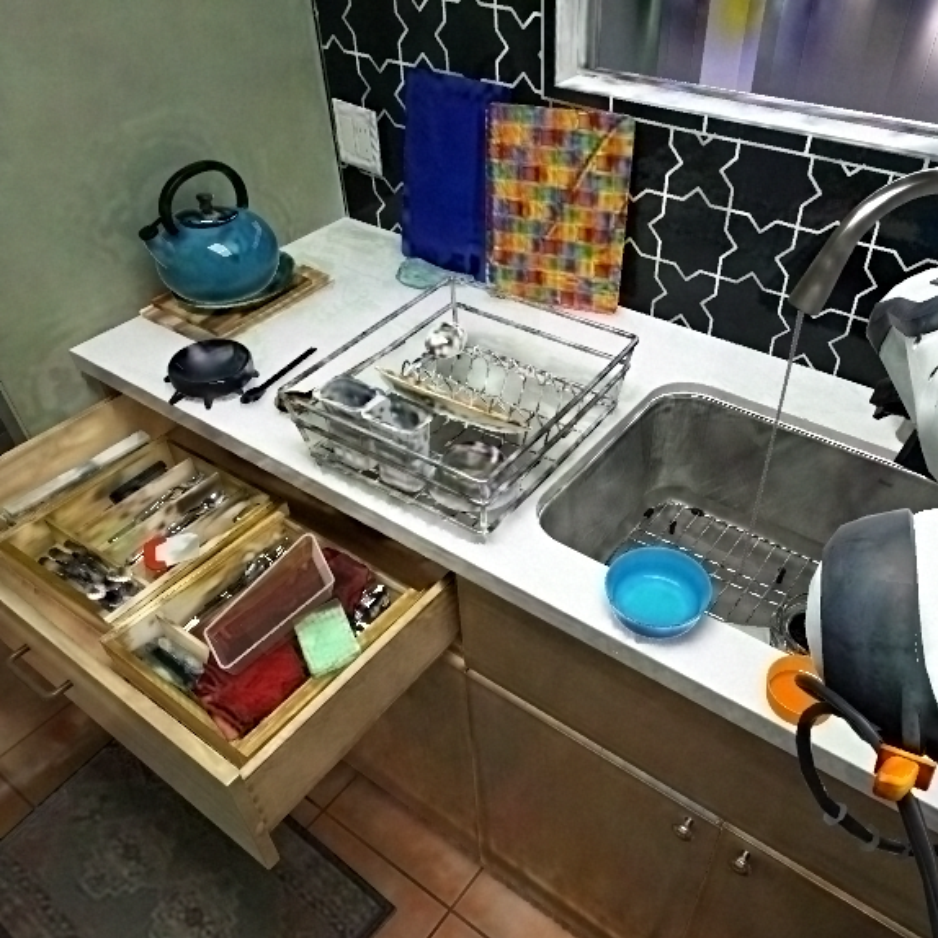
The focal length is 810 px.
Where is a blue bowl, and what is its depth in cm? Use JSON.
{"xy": [649, 603], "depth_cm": 92.9}
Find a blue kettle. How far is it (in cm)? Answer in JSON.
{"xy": [249, 267], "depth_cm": 133.7}
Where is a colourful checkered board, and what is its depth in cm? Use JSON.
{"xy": [574, 209], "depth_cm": 132.8}
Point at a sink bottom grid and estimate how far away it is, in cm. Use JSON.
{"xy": [646, 515], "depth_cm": 136.0}
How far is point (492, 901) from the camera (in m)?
1.59
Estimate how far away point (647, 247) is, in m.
1.34
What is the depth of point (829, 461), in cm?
119.8
